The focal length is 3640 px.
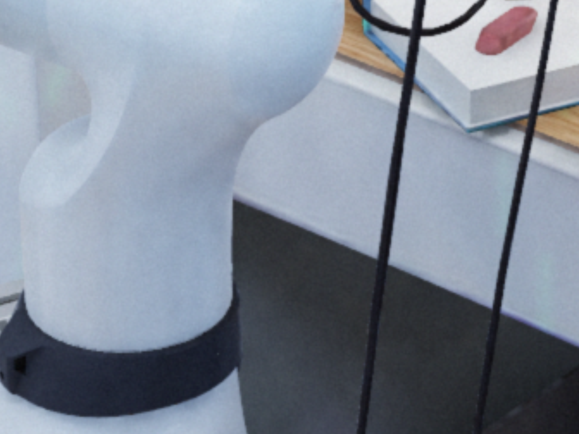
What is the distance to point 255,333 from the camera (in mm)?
2967

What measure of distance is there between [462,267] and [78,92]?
1.017 ft

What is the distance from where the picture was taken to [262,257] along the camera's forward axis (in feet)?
9.644

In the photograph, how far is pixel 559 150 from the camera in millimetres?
2425

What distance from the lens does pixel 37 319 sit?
6.271ft

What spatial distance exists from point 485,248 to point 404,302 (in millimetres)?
625

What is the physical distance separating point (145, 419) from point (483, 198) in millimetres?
613

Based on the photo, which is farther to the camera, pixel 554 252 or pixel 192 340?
pixel 554 252

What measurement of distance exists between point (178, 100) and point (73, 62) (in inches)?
2.58

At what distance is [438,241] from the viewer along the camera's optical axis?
2.521 metres

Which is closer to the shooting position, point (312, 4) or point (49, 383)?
point (312, 4)

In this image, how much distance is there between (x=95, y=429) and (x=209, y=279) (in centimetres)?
9.9

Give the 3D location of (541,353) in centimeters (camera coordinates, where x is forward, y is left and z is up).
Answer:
(331.1, -23.0, -12.5)

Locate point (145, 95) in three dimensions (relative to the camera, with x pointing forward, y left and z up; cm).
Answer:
(178.6, 7.1, 6.0)

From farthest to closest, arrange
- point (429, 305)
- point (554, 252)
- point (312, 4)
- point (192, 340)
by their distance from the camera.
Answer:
point (429, 305), point (554, 252), point (192, 340), point (312, 4)

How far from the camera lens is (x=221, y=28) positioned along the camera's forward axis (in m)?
1.747

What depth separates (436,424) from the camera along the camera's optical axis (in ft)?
10.557

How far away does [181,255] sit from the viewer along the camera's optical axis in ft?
6.134

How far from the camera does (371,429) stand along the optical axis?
3142 millimetres

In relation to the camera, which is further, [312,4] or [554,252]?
[554,252]

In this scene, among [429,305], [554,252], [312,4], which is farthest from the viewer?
[429,305]

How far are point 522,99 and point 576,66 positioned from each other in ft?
0.142

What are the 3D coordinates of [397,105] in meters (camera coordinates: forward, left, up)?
(2.494, -0.074, 0.076)
